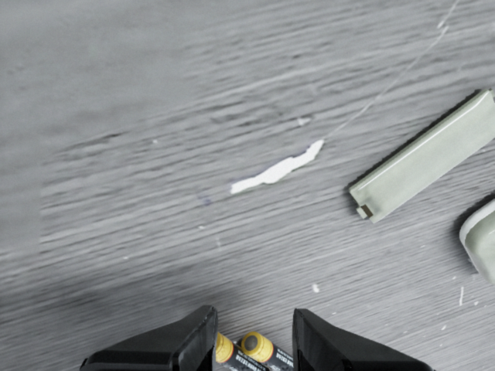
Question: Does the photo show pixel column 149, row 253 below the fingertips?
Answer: no

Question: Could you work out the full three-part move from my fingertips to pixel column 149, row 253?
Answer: left by 4 cm; up by 3 cm; forward by 1 cm

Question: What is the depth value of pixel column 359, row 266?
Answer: 23 cm

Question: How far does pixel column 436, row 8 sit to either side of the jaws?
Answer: right by 5 cm

